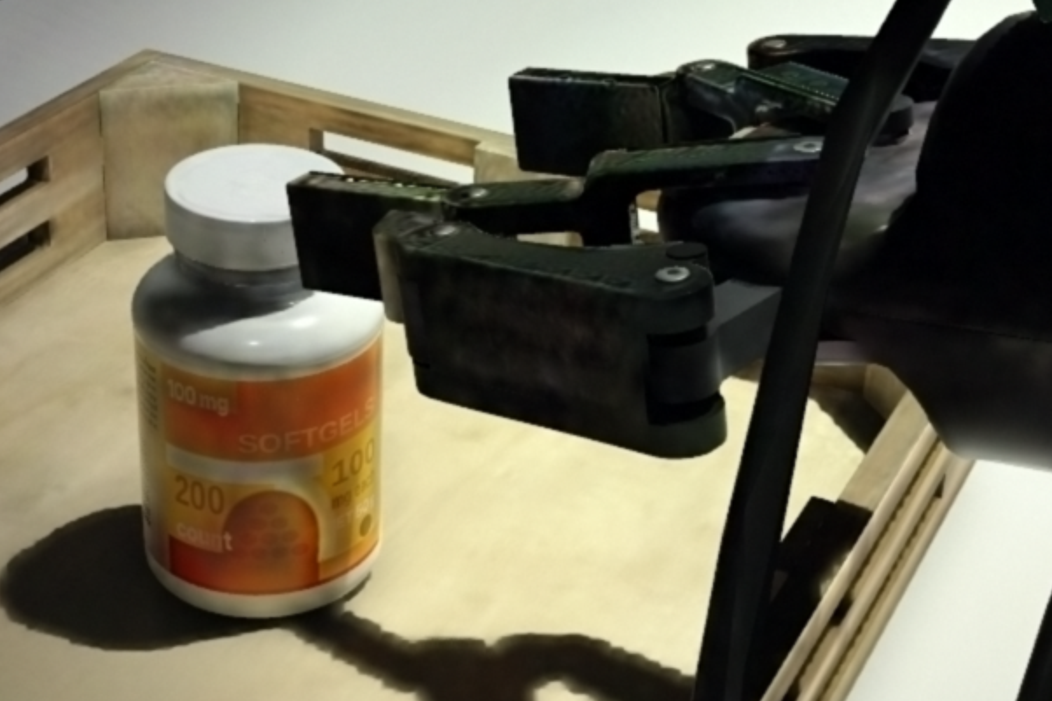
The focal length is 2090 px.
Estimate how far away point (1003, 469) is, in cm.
55.7
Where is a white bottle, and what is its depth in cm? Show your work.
Pixel: (273, 534)
Endpoints: (138, 432), (382, 434)
Size in pixels = sqrt((382 - 138)^2 + (434 - 432)^2) = 244 px
Physical size: about 5.4 cm
Depth = focal length * physical size / size in pixels = 2090 * 5.4 / 244 = 46.3 cm
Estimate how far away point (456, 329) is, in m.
0.331
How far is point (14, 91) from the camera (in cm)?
74.1
